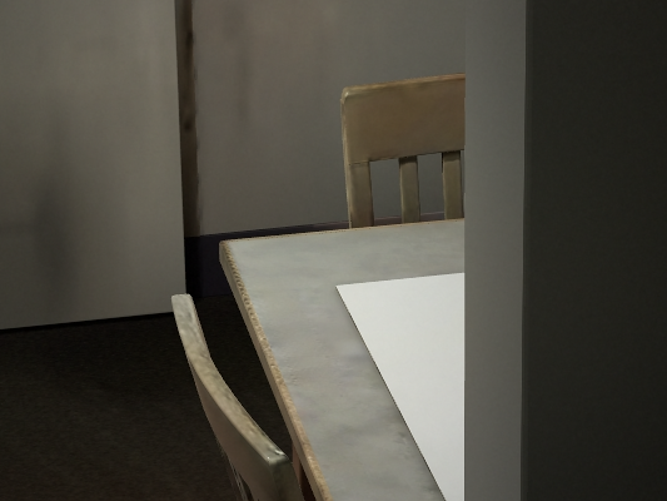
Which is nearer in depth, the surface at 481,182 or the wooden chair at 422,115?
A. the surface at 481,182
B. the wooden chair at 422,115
A
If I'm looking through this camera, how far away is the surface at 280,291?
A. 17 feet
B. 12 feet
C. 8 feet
B
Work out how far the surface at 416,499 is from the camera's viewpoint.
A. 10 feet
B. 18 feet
A
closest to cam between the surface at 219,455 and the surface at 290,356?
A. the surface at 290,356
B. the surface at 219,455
A
